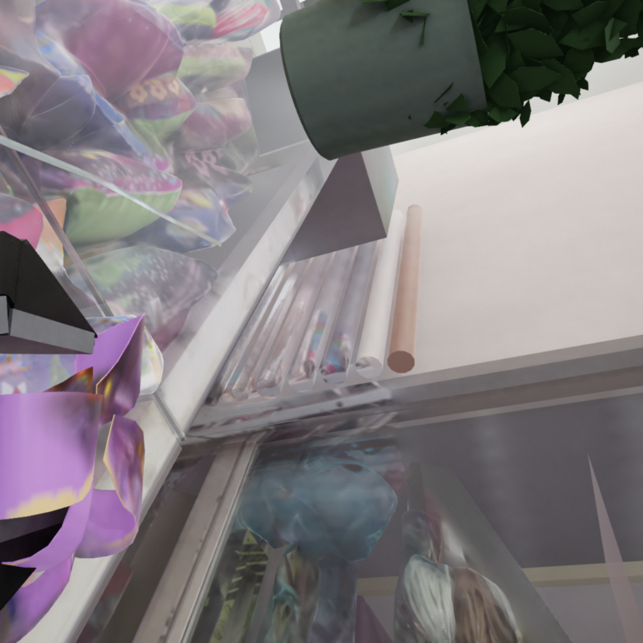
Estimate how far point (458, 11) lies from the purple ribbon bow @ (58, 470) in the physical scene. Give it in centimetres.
72 centimeters
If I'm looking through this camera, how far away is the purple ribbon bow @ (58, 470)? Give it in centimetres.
10 centimeters
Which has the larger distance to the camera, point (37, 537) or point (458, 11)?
point (458, 11)
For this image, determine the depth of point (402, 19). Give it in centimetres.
69 centimeters
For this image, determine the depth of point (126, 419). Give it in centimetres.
16 centimeters
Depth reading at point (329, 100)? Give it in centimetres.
75 centimeters
